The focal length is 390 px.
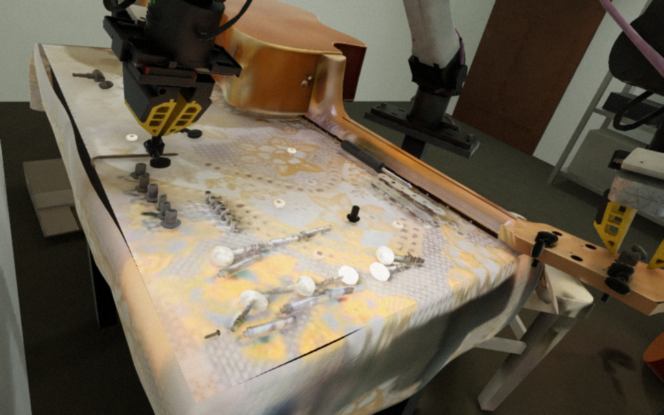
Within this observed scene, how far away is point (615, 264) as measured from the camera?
359mm

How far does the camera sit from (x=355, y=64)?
27.77 inches

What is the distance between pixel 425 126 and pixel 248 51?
33.5 centimetres

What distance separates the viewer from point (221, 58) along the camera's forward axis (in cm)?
38.0

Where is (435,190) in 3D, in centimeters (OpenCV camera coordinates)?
(12.7, -2.0, 48.3)

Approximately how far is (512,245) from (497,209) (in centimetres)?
5.4

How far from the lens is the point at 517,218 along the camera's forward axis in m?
0.447

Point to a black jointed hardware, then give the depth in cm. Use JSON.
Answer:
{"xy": [156, 142], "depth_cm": 40.7}

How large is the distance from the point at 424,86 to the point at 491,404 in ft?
2.744

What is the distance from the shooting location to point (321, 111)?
2.001 feet

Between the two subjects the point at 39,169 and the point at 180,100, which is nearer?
the point at 180,100

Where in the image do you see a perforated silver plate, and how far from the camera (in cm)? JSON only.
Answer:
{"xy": [388, 180], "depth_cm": 48.8}

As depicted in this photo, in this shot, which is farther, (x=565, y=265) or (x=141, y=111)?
(x=565, y=265)

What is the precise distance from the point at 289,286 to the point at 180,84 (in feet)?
0.654

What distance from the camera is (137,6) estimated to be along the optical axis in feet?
1.181

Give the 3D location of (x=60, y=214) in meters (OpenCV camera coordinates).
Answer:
(-0.866, 0.024, 1.256)

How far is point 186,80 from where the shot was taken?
344mm

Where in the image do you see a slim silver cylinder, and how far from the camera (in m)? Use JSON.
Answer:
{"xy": [263, 330], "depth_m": 0.259}

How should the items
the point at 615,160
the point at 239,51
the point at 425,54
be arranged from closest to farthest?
the point at 615,160, the point at 239,51, the point at 425,54

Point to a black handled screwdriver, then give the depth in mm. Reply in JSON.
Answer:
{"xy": [363, 154], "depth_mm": 530}

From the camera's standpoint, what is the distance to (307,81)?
59.8cm
